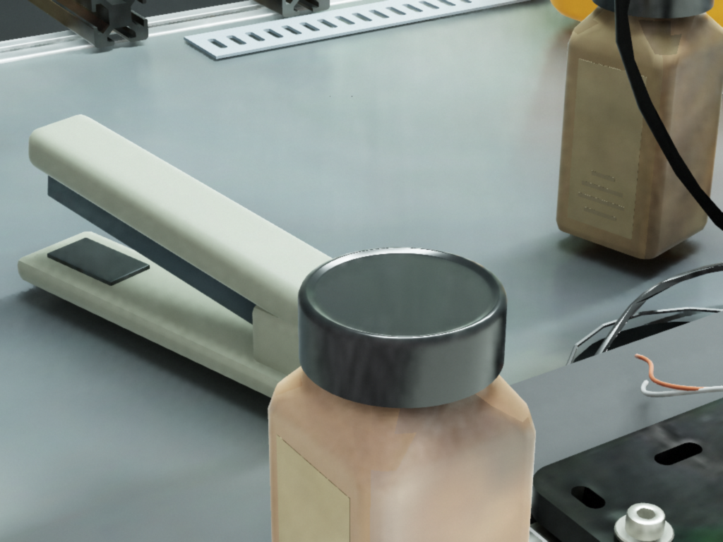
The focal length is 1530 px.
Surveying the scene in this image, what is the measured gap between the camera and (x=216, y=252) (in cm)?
46.9

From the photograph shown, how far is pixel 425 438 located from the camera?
0.999 feet

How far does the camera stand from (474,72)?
0.762 m

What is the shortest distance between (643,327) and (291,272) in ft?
0.454

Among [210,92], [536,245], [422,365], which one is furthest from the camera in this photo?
[210,92]

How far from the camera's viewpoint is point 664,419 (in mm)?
460

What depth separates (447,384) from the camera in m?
0.300

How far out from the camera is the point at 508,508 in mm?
323

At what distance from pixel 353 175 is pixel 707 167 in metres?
0.153

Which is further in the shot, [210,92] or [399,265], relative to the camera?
[210,92]

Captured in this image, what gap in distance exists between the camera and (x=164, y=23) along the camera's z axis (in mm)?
836

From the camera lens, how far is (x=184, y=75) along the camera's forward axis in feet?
2.477

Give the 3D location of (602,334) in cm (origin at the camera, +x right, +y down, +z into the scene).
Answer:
(8.2, 2.2, 52.2)

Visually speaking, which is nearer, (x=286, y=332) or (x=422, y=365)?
(x=422, y=365)

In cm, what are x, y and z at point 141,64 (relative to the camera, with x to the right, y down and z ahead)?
(-11.0, -10.4, 77.0)

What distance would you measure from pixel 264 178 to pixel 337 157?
1.51 inches

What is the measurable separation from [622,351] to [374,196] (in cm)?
16.1
